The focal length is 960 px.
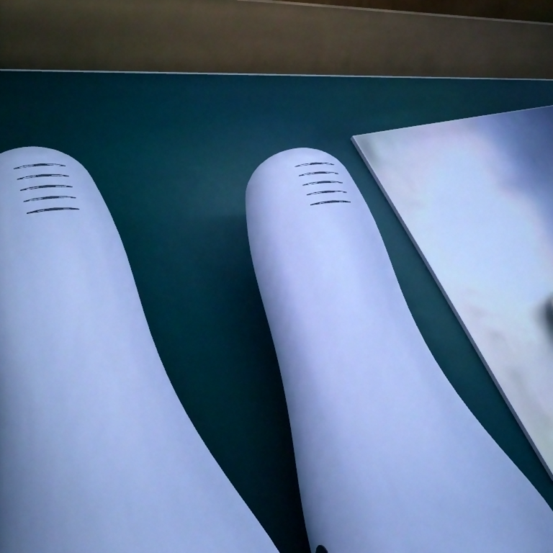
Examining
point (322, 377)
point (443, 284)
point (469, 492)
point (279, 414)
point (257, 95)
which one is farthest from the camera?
point (257, 95)

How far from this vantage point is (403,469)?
10.51 inches

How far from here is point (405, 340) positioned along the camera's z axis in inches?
11.87

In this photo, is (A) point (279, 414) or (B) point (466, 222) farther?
(B) point (466, 222)

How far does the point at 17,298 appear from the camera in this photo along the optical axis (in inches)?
10.26

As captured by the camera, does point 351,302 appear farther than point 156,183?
No

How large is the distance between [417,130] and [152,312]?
0.167 metres

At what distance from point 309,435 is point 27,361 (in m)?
0.086

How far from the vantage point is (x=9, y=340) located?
0.257 m

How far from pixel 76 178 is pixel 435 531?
0.467ft

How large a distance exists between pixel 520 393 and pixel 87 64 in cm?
21.2

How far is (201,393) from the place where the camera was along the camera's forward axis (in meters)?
0.314

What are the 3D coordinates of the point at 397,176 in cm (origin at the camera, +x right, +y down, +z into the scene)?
(5.1, -4.2, 40.7)

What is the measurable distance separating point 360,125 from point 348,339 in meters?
0.152

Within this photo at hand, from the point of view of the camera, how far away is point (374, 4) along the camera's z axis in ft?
2.223

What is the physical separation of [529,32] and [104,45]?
225 millimetres

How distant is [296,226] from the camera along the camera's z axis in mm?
312

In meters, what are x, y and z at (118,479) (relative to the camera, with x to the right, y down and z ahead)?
(-0.038, 0.049, 0.233)

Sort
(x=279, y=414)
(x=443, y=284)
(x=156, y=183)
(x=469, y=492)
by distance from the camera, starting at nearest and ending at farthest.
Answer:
(x=469, y=492)
(x=279, y=414)
(x=156, y=183)
(x=443, y=284)

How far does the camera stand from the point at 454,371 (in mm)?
361

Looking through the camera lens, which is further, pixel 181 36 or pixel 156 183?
pixel 181 36

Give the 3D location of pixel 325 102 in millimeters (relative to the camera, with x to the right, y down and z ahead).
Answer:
(22, -76, 420)

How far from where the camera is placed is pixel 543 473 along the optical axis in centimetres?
35.0
